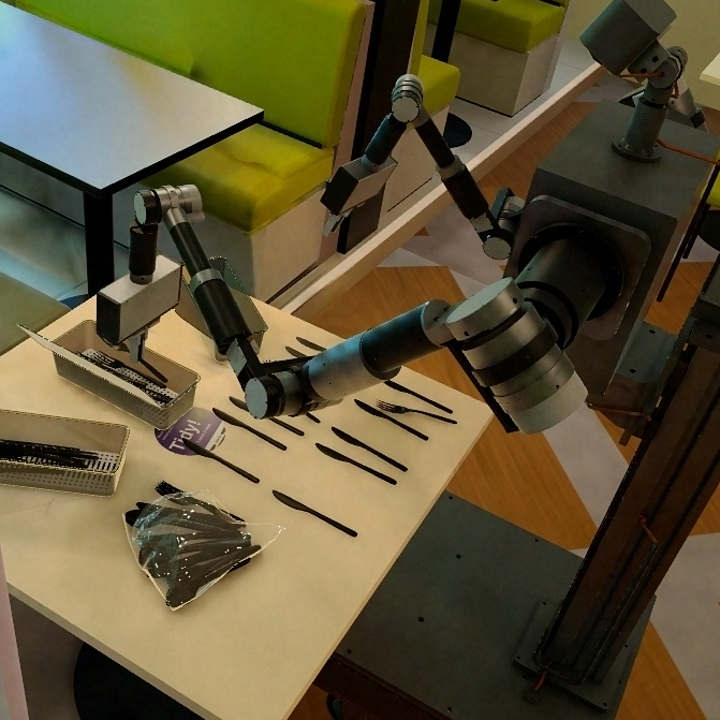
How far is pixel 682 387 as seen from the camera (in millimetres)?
1245

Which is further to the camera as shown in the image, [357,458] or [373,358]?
[357,458]

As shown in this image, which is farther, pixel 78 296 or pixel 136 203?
pixel 78 296

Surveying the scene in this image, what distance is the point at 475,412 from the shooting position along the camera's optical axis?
1.693m

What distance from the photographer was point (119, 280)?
140.3cm

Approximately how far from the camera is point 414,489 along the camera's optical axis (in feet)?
4.965

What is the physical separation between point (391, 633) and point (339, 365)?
2.615 ft

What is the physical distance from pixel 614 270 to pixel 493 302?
0.758ft

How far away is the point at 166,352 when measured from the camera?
169.2cm

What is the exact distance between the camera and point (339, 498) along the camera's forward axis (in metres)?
1.472

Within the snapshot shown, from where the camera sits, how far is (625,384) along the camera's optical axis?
1276 millimetres

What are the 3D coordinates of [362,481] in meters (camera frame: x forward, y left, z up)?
(1.510, -0.004, -0.204)

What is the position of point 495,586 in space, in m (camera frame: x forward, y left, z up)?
(1.832, -0.276, -0.463)

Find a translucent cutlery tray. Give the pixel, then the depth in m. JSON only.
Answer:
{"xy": [104, 484], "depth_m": 1.375}

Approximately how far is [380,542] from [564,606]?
1.292 feet

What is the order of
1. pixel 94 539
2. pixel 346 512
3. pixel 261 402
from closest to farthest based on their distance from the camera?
pixel 261 402, pixel 94 539, pixel 346 512

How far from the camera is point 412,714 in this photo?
1.633 m

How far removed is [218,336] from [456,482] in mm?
1481
